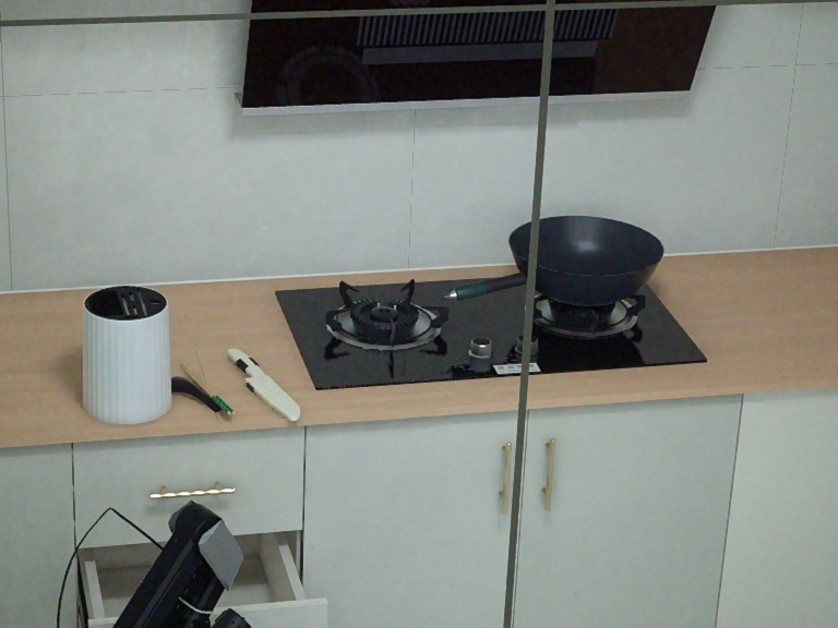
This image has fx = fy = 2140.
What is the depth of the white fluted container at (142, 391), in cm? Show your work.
Real size: about 24.1 cm
Edges: (127, 285), (127, 424)
Size in the image = 424 - 285 = 139 px
Distance from the camera = focal length * real size / size in the image = 2140 * 24.1 / 139 = 371.0 cm
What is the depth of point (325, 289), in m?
4.205
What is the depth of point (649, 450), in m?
3.950
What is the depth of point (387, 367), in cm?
390.4
